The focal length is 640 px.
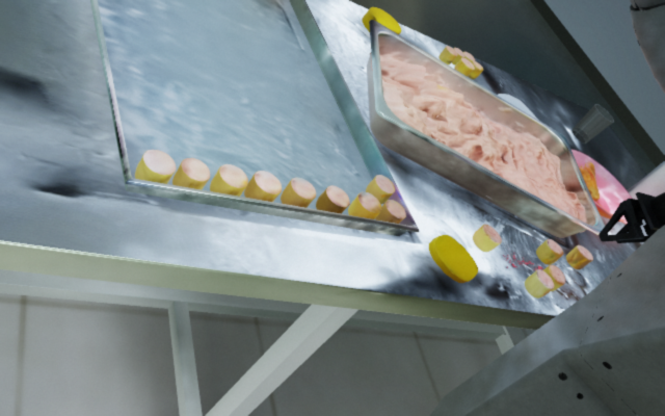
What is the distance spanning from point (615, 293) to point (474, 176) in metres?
0.51

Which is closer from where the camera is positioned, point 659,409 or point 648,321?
point 648,321

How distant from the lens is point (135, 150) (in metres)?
0.75

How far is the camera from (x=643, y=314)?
49.7 cm

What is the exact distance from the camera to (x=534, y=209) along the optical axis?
115.8cm

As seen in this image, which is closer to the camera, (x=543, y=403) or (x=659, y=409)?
(x=659, y=409)

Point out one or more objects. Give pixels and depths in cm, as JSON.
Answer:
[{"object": "drinking glass", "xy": [594, 118], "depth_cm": 164.1}, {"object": "short food cylinder", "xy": [578, 258], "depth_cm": 117.1}]

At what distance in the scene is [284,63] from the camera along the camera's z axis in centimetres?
107.7

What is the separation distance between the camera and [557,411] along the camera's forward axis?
603mm

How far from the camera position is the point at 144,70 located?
858 mm

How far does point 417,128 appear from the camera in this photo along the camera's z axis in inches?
42.13

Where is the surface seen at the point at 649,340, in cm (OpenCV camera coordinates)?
(22.6, 9.4, 45.5)

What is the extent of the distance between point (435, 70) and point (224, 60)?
49.2cm

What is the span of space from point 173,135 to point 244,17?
15.31 inches

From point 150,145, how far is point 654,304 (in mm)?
563

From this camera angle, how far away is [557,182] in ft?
4.26

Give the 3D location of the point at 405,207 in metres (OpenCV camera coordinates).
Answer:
(0.108, -0.001, 0.941)

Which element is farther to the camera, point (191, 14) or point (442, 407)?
point (191, 14)
